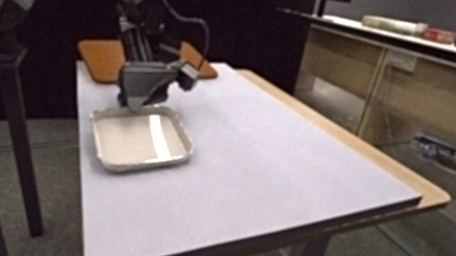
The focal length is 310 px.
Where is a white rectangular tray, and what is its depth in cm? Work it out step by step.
Location: (119, 146)
Edges: (94, 142), (184, 129)
Span in the image = √((184 − 94)² + (142 − 129)²) = 91 px
True span ≈ 15.1 cm
Distance from the camera = focal length × true span ÷ span in the image = 310 × 15.1 ÷ 91 = 51.4 cm
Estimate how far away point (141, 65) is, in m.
0.56
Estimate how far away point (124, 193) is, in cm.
41.8
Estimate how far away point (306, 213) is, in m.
0.42
